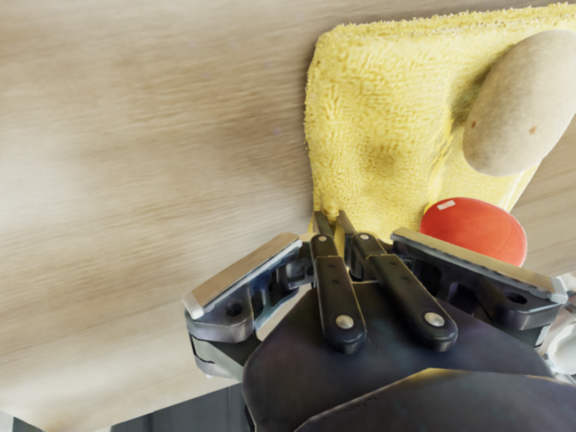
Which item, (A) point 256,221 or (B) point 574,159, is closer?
(A) point 256,221

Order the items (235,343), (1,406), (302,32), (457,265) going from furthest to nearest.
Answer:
1. (1,406)
2. (302,32)
3. (457,265)
4. (235,343)

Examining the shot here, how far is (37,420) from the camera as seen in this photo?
0.228 metres

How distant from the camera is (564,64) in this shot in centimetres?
9.5

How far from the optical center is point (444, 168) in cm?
16.4

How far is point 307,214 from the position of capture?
176mm

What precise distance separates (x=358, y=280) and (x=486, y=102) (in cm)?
10.2

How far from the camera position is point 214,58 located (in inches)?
4.64

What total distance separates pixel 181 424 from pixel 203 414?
0.075m

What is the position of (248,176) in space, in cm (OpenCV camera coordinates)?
(-2.4, -2.4, 15.2)

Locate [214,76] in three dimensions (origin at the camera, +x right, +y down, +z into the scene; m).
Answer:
(-0.036, -0.068, 0.121)

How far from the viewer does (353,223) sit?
6.77 inches

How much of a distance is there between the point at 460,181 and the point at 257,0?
16.6 cm

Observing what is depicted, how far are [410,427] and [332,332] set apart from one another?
35 mm

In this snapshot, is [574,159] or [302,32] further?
[574,159]

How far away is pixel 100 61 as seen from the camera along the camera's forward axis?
10.9 centimetres

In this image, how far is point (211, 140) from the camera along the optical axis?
136mm
